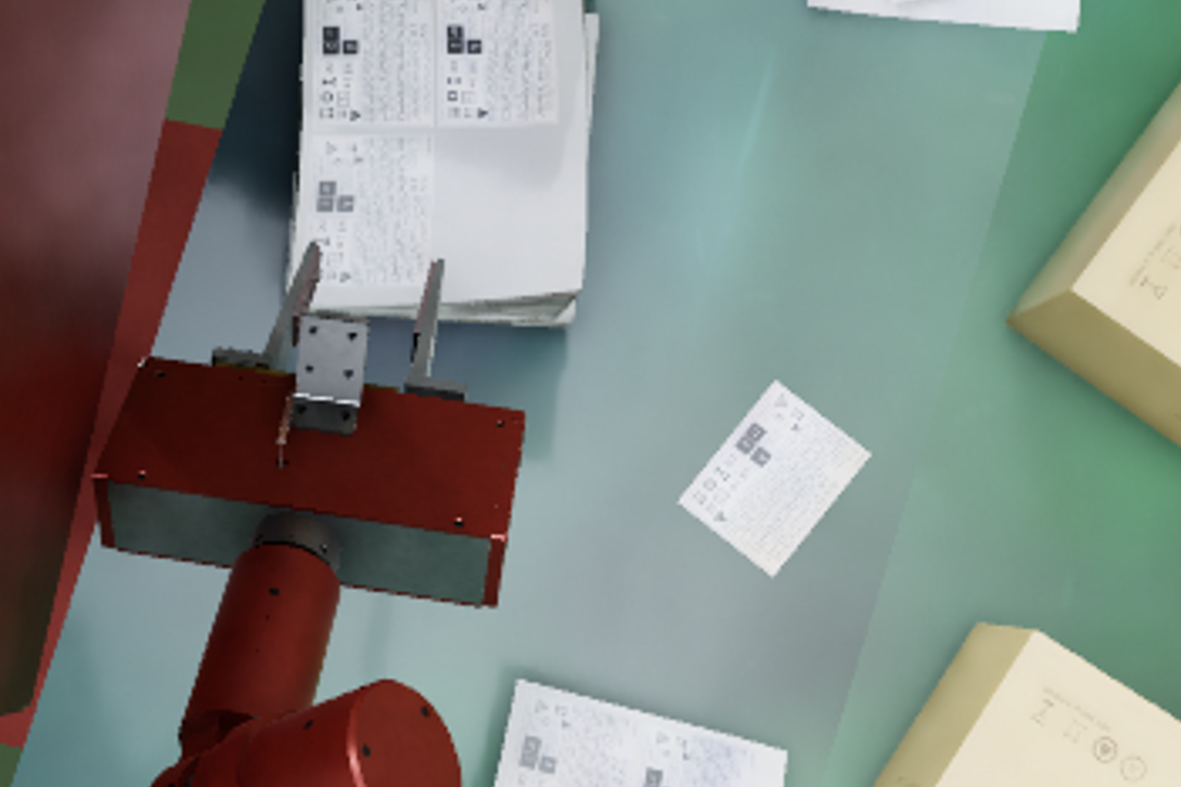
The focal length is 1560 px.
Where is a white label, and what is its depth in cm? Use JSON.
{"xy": [772, 448], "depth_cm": 81.7}
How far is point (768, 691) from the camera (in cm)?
81.0
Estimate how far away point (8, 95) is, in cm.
46.4
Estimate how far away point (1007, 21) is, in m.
0.823
